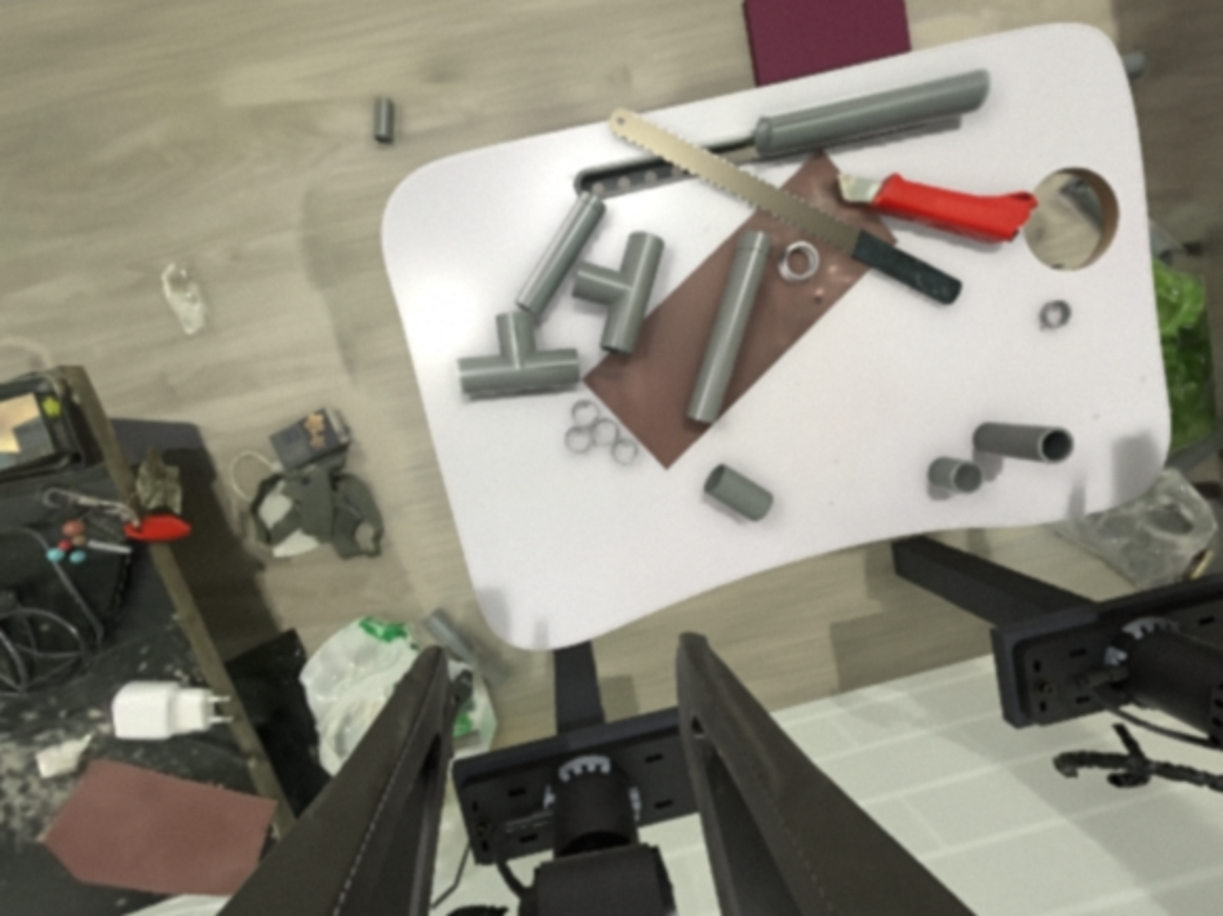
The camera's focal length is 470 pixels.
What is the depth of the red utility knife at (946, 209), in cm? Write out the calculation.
Physical size ≈ 13.6 cm
Opposite edges: (840, 194), (1025, 220)
Size in the image = √((1025 - 840)² + (220 - 194)²) = 187 px
Depth = focal length · physical size / size in the image = 470 · 13.6 / 187 = 34.2 cm
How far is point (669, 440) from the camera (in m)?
0.360
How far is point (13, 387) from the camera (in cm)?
34.5
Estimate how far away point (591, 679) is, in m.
0.481
